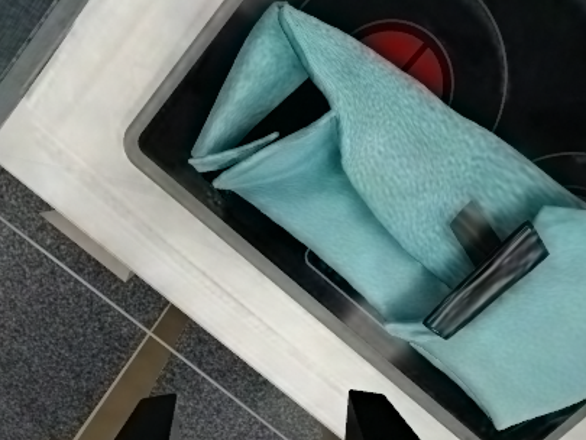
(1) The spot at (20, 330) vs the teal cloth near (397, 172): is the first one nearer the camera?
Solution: no
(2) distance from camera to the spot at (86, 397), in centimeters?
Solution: 76.4
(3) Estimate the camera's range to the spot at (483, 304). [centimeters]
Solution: 18.1
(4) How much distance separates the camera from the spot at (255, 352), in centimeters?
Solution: 20.7
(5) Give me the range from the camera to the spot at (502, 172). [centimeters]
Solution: 18.3
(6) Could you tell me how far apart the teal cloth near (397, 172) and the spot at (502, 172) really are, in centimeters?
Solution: 4.9
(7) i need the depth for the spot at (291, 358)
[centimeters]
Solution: 20.9
